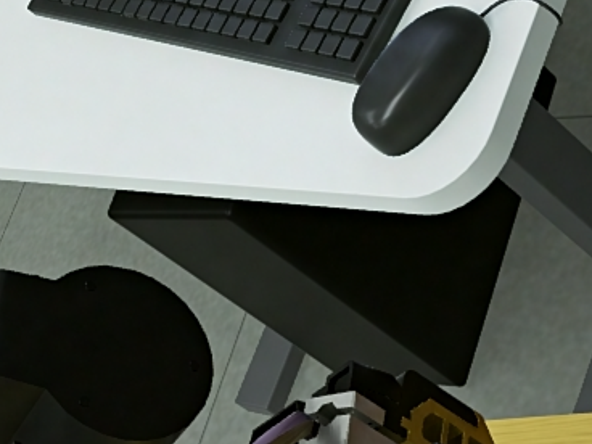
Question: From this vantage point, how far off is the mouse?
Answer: 47 inches

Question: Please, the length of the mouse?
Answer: 4 inches

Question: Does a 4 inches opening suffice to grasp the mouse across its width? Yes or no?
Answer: yes

